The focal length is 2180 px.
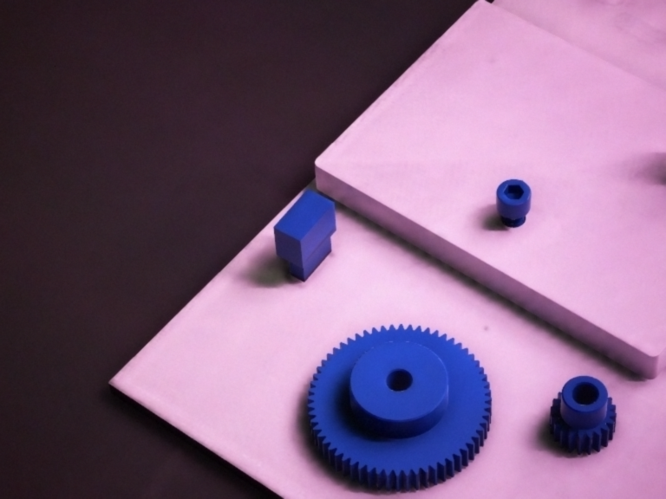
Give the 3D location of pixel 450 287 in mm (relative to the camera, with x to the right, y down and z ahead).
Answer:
(42, 14, 783)

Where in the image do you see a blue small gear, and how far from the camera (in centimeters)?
[574, 410], 72.3 centimeters

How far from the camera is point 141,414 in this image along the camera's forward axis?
0.763 m

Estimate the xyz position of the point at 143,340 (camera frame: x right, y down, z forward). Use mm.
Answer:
(-68, 33, 783)

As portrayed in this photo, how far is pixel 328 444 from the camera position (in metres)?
0.733

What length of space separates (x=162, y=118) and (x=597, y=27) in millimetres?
174

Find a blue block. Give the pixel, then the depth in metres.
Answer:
(318, 223), 0.772 metres

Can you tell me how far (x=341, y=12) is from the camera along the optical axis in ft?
2.890

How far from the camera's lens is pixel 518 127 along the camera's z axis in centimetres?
81.1

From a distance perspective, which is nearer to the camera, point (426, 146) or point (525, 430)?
point (525, 430)

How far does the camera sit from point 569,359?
76.1 centimetres

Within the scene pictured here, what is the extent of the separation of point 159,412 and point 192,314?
0.043 metres

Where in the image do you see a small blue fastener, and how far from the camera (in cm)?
(507,202), 77.0 cm

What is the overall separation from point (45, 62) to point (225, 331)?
16.0 cm

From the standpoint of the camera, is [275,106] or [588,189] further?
[275,106]

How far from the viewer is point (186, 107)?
852mm

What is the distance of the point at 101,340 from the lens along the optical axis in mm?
784

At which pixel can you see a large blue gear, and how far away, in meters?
[408,437], 0.731 meters

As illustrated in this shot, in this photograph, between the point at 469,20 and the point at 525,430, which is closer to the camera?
the point at 525,430

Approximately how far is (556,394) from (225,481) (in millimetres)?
117

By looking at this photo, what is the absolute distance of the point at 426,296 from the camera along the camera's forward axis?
78.1 centimetres
